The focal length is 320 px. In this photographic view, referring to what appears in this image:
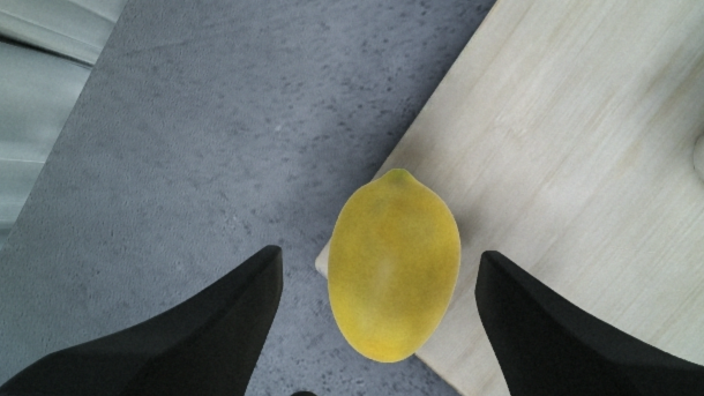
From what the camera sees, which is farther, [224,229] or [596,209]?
[224,229]

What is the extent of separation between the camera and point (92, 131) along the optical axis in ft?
0.991

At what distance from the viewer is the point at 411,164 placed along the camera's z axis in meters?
0.181

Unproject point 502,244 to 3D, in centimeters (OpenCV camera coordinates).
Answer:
(8.1, 2.4, 16.5)

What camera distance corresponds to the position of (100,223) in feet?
0.977

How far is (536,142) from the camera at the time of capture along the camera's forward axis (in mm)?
159

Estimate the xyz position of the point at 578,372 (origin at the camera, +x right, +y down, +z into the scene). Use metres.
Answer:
(0.045, 0.034, 0.061)

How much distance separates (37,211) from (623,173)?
0.465m

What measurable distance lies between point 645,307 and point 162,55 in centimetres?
36.5

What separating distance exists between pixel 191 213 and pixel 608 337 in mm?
268

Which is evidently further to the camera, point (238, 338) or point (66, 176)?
point (66, 176)

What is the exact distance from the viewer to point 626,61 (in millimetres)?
144

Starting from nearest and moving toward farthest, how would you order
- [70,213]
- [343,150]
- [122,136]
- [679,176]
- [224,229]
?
[679,176]
[343,150]
[224,229]
[122,136]
[70,213]

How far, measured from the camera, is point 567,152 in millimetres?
154

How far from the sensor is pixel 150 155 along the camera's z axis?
0.278m

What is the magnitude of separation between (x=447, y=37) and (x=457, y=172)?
0.291ft

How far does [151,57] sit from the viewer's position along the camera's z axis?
278 millimetres
